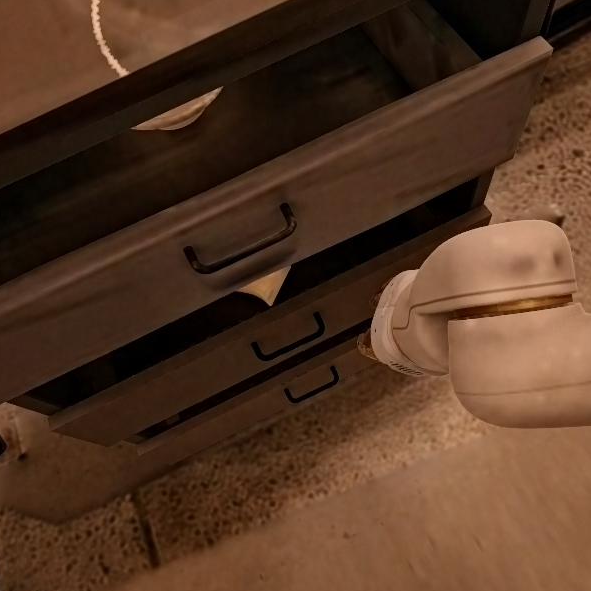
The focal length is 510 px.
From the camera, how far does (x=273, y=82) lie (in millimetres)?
597

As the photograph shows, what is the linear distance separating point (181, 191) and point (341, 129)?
0.22 metres

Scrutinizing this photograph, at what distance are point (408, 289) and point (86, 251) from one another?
25.5 cm

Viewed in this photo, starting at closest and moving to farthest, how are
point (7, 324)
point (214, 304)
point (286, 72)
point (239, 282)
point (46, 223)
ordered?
1. point (7, 324)
2. point (239, 282)
3. point (46, 223)
4. point (286, 72)
5. point (214, 304)

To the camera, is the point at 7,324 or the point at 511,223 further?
the point at 7,324

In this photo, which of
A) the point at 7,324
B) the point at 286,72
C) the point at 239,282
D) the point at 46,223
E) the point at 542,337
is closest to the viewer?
the point at 542,337

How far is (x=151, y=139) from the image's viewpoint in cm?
58.9

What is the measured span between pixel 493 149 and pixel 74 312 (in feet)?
1.37

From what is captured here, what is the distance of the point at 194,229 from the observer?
402mm

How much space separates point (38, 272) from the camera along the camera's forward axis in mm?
391

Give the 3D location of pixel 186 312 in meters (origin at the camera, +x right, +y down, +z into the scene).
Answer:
(-0.109, 0.017, 0.508)

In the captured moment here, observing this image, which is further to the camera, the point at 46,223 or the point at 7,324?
the point at 46,223

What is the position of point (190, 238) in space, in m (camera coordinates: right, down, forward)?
(-0.085, -0.046, 0.410)

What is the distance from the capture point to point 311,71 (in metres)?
0.59

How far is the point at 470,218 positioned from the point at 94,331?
45.3cm

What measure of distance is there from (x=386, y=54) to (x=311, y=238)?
0.838 feet

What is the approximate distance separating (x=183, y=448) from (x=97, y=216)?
1.601ft

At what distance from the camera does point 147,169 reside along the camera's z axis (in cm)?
57.2

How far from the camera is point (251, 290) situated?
738 millimetres

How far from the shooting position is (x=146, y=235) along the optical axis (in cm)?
39.1

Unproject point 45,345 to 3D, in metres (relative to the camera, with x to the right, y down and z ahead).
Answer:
(-0.222, 0.044, 0.449)

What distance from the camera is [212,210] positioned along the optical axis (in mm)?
392

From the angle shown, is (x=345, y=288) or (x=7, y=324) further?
(x=345, y=288)
